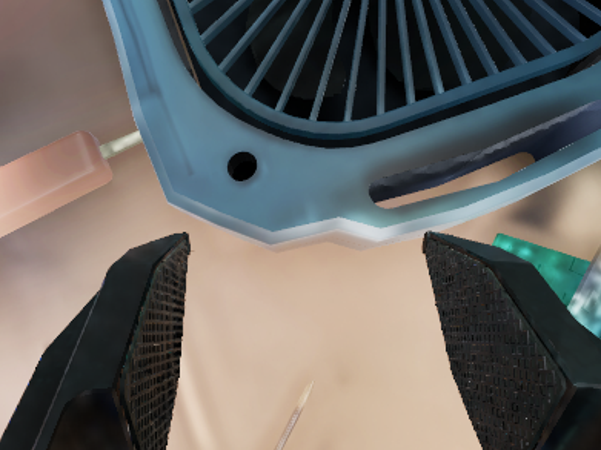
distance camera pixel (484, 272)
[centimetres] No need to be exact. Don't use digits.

eight centimetres

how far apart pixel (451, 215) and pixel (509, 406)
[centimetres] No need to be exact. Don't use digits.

eight centimetres

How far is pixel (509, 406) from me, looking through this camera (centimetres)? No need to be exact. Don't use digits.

seven centimetres

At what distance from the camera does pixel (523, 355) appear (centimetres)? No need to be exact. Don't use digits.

seven centimetres

